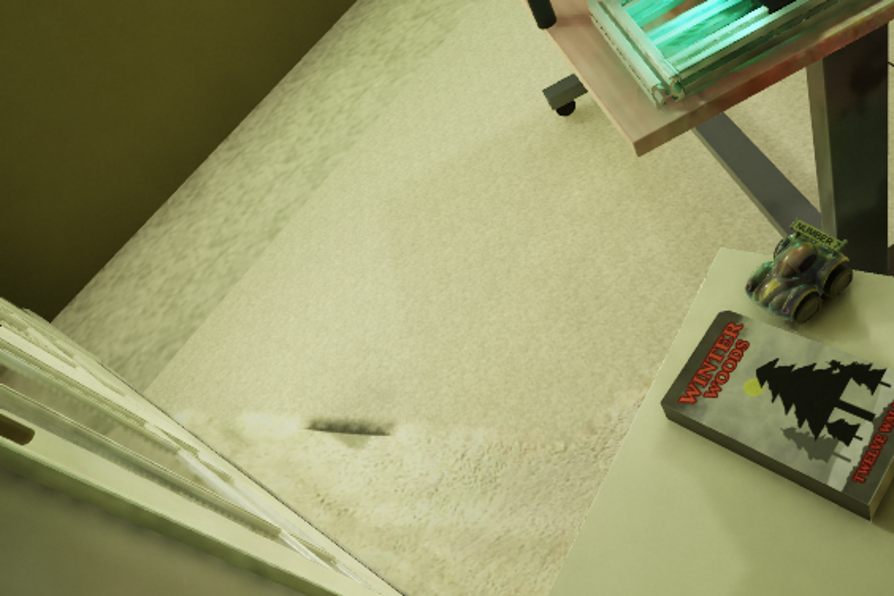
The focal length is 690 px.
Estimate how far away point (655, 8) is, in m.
1.001
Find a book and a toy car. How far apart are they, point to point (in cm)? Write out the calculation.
Book: at (850, 435), depth ≈ 50.4 cm
Toy car: at (802, 273), depth ≈ 59.0 cm
Difference across the image ≈ 12.1 cm
Depth difference = 59.0 - 50.4 = 8.6 cm
Straight-line distance = √(difference across the image² + depth difference²) = √(12.1² + 8.6²) = 14.8 cm
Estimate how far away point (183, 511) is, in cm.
75.6
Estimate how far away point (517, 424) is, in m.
1.558
